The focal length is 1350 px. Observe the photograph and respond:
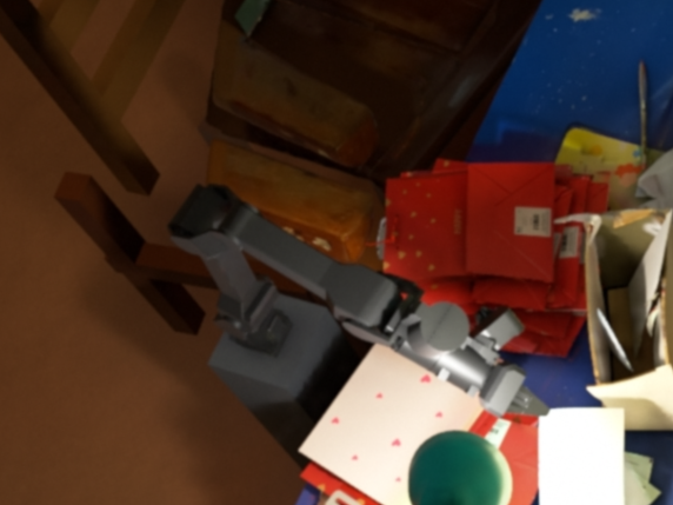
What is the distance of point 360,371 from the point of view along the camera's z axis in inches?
73.95

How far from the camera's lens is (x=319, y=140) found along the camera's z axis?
2131 millimetres

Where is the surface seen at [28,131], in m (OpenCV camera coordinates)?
(-0.668, -0.261, 3.062)

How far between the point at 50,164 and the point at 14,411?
581 millimetres

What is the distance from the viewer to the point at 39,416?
2.673 m

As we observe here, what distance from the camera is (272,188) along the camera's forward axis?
6.971 ft

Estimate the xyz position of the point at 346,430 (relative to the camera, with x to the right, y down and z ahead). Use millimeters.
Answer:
(13, 240, 1828)

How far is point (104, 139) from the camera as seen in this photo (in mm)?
2426

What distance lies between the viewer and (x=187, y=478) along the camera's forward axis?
2.504 metres

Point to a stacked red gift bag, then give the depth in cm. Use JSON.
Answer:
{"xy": [574, 244], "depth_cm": 190.1}

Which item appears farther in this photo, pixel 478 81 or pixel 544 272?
pixel 478 81

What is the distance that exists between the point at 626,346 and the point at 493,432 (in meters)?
0.229

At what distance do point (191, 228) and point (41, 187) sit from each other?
1382 mm

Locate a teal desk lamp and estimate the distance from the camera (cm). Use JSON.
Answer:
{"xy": [450, 489], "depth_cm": 129.3}

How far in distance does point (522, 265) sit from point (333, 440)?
1.169 ft

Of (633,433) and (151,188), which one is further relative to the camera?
(151,188)

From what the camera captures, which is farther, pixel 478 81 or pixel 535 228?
pixel 478 81

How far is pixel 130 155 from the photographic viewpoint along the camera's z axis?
250.0cm

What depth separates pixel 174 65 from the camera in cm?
303.2
